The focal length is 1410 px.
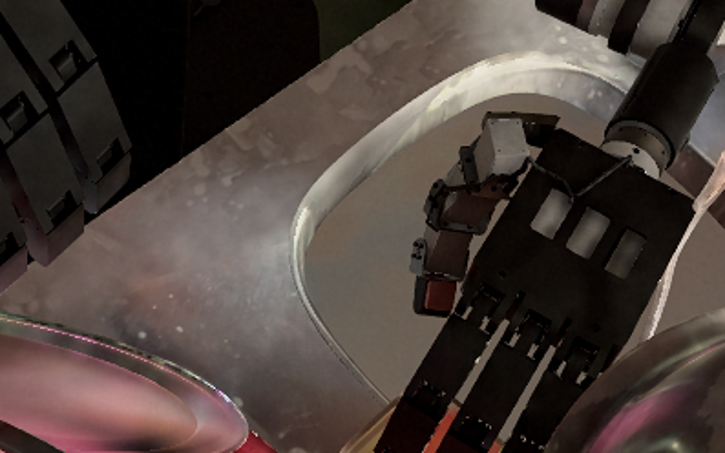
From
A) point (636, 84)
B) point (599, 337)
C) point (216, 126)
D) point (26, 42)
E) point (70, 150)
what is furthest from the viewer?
point (216, 126)

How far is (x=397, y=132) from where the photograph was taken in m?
1.237

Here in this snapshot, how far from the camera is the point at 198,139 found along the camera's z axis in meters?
1.773

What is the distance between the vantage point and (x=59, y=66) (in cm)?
64.3

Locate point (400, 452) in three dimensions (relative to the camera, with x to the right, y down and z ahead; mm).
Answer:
(25, 145, 908)

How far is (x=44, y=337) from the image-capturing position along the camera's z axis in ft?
2.263

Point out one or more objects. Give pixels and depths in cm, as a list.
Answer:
- sink basin [347,172]: 120.8 cm

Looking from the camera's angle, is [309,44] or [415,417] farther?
[309,44]

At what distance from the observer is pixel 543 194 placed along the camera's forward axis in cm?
92.1

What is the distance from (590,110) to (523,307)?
0.482 meters

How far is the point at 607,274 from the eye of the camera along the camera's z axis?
0.895m

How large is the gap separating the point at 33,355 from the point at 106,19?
655 millimetres

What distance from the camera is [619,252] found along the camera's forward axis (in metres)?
0.919

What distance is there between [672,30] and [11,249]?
1.836 feet

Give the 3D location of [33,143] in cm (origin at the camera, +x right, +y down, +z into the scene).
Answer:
(-15.1, -3.8, 63.8)

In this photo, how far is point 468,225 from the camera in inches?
39.15

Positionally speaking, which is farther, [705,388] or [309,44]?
[309,44]

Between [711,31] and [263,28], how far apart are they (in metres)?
0.952
